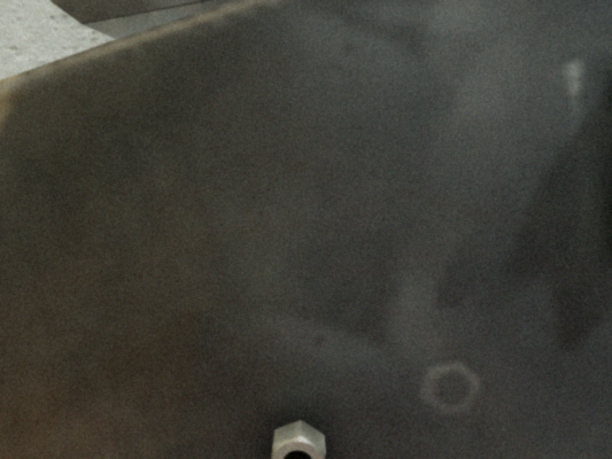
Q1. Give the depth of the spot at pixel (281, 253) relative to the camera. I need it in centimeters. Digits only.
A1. 10.7

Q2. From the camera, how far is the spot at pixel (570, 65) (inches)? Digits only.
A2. 3.8

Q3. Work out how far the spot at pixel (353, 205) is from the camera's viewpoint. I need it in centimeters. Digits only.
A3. 10.4

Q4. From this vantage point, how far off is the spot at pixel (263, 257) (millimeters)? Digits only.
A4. 107

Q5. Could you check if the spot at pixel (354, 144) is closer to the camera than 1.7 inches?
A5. nope

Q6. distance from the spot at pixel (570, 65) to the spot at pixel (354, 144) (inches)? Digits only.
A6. 1.9

